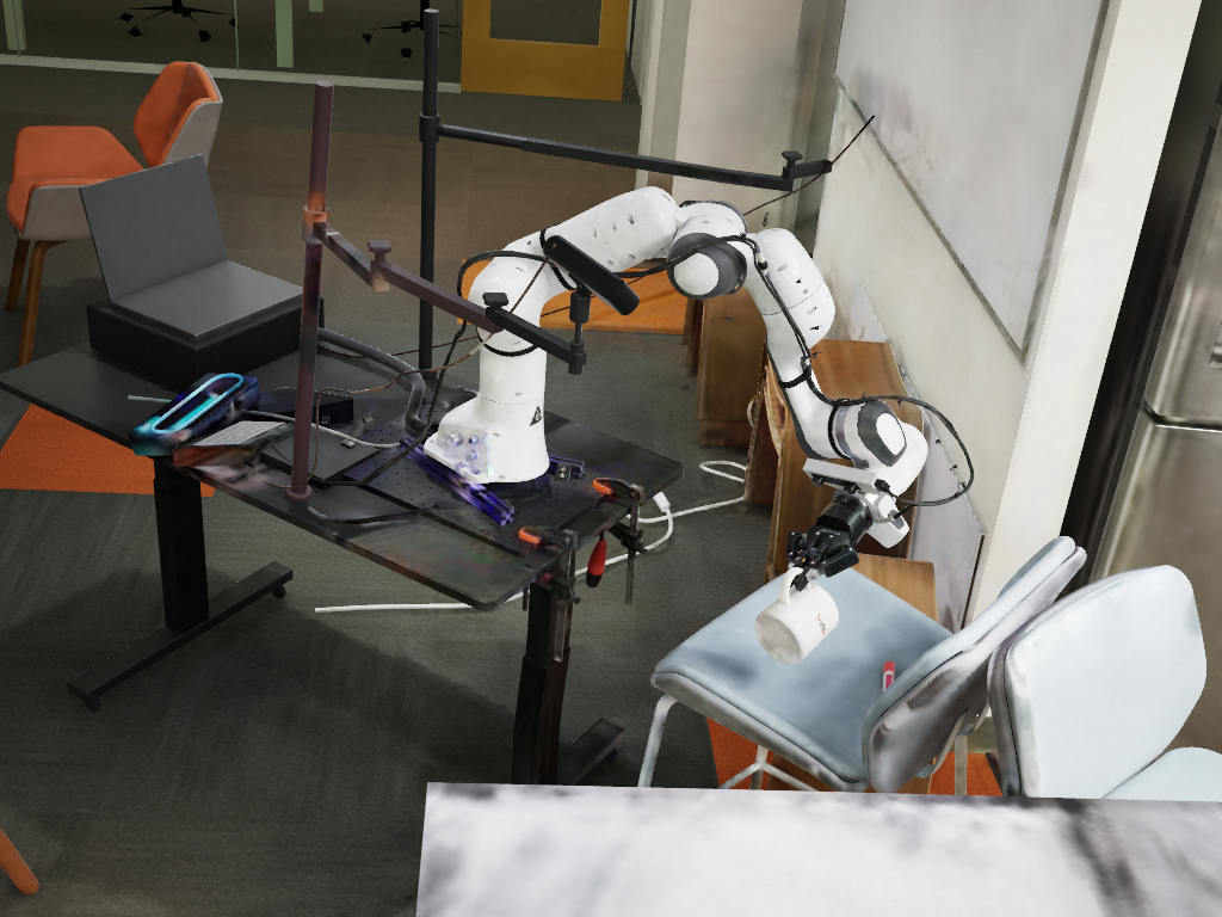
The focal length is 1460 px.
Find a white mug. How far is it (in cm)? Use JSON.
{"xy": [809, 619], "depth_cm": 226.4}
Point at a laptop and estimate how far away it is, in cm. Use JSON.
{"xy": [147, 222], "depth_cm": 292.4}
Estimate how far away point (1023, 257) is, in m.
2.858
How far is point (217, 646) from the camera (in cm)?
333.5
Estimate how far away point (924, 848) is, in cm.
154.8
